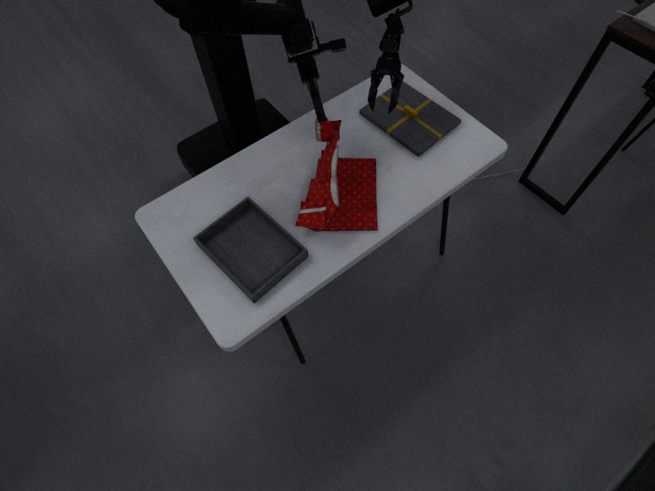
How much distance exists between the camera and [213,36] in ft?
5.22

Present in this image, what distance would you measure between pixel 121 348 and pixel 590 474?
2.04m

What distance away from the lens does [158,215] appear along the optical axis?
1.44 m

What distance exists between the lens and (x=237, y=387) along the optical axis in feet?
6.19

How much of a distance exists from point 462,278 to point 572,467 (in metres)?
0.88

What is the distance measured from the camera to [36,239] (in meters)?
2.28

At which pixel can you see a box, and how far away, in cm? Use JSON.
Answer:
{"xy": [240, 254], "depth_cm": 135.1}

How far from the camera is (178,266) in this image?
4.396ft

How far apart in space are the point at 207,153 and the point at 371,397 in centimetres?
142.2

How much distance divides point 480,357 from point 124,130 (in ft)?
7.82

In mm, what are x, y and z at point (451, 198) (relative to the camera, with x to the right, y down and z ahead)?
(672, -255, 2353)

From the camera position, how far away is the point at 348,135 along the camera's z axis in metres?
1.59

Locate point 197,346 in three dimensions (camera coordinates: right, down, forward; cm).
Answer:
(-59.1, 46.0, 198.0)

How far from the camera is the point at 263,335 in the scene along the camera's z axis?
2.00 metres

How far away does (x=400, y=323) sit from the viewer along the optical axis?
201.2 centimetres

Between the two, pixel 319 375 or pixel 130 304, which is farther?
pixel 130 304

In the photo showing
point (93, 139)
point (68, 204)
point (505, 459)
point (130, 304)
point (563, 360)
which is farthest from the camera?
point (93, 139)

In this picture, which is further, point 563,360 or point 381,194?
point 563,360
